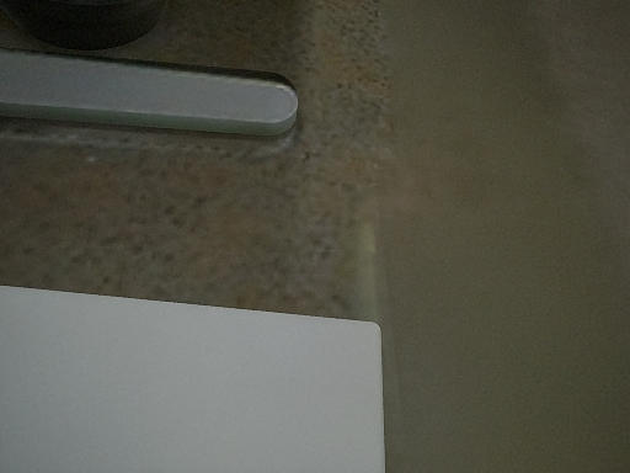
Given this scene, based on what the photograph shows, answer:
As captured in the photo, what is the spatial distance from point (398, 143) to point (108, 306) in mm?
471

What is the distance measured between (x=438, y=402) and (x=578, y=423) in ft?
0.40

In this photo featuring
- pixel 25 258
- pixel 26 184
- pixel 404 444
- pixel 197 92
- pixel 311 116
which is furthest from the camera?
pixel 311 116

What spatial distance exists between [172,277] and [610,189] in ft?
1.57

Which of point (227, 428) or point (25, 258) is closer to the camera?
point (227, 428)

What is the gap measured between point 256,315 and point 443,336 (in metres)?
0.35

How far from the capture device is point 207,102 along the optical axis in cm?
52.5

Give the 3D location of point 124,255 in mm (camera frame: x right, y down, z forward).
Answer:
(-166, 17, 466)

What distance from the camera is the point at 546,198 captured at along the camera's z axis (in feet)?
1.87

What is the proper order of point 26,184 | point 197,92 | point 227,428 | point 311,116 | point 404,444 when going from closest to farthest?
point 227,428
point 404,444
point 26,184
point 197,92
point 311,116

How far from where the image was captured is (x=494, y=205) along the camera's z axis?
0.56m

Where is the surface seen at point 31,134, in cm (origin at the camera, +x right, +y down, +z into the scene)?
(-27.3, -9.8, 51.3)

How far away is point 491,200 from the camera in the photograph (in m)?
0.56

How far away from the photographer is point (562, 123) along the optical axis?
63.3cm

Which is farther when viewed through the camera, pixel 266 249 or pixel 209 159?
pixel 209 159

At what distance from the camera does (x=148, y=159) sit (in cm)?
51.9

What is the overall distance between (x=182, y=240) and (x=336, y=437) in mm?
367

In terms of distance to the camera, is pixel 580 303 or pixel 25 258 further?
pixel 580 303

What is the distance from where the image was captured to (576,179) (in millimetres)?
592

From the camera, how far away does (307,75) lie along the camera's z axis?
60.8 centimetres

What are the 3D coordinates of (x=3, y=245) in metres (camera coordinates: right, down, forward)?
(-0.265, 0.008, 0.454)

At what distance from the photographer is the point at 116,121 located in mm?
518

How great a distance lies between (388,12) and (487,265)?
36.5 centimetres
